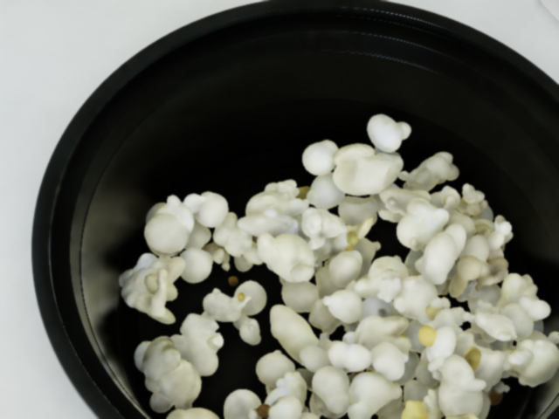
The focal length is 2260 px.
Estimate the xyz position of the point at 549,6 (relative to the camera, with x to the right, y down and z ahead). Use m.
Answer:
(0.094, -0.071, 0.786)

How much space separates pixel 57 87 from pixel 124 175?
0.224 ft

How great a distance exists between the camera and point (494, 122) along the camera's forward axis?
715 millimetres

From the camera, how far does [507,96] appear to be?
708 millimetres

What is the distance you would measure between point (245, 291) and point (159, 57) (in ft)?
0.256

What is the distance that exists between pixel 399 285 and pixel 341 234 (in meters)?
0.032

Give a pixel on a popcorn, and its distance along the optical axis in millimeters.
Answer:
(465, 389), 666 millimeters

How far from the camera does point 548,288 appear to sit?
2.329 ft

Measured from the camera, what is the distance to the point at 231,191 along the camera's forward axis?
73.7 centimetres

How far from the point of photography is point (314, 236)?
27.29 inches

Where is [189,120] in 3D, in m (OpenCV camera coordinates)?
(-0.028, -0.028, 0.718)

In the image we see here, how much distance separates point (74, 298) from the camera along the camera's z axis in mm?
659

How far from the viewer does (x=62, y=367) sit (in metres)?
0.644

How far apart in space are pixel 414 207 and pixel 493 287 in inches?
1.40

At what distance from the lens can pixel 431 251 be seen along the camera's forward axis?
2.253 feet
